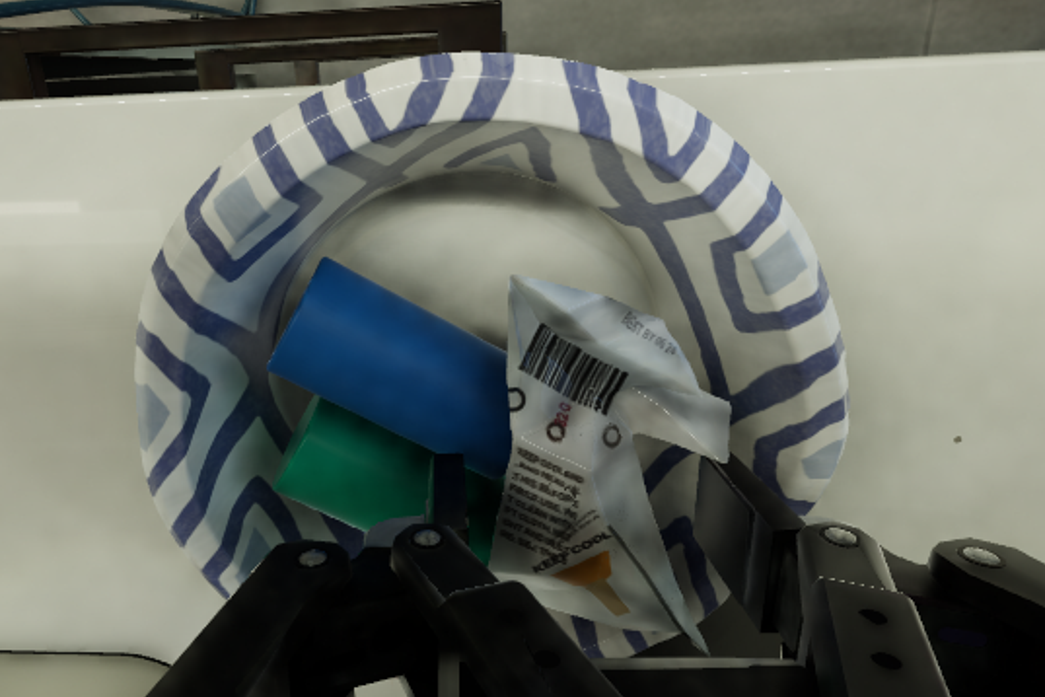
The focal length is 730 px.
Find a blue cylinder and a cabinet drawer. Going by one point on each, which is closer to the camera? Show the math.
Blue cylinder: pixel (401, 376), depth ≈ 15.8 cm
Cabinet drawer: pixel (464, 22), depth ≈ 26.7 cm
Comparison: 15.8 < 26.7
Answer: blue cylinder
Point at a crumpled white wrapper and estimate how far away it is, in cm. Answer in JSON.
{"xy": [629, 376], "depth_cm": 15.7}
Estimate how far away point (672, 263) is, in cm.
16.4
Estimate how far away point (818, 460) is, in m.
0.156
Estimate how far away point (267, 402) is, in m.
0.188
